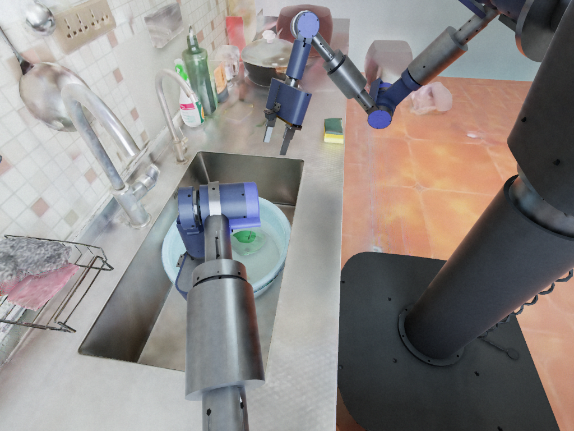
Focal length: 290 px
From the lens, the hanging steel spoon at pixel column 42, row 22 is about 0.491m away.
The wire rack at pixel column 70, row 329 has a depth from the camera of 0.422m.
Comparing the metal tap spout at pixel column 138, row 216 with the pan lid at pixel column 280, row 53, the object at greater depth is the pan lid.
